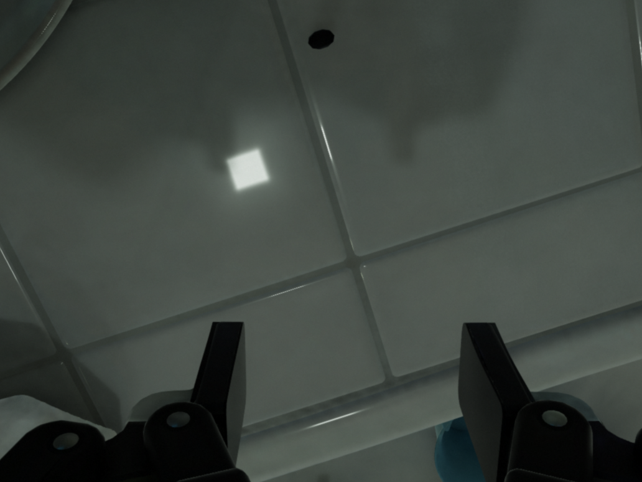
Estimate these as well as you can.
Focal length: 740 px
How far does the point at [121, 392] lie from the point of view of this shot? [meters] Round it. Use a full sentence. The point at [121, 392] is at a depth of 0.28m.
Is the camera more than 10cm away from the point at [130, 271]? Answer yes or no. yes
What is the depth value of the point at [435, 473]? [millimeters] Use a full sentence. Measured from the camera, the point at [435, 473] is 571mm away.
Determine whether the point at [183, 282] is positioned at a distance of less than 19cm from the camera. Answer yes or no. no
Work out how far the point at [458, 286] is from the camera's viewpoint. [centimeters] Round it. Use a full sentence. The point at [458, 286] has a depth from the camera of 28cm.
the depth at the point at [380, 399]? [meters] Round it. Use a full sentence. The distance from the camera to the point at [380, 399] is 0.29m.
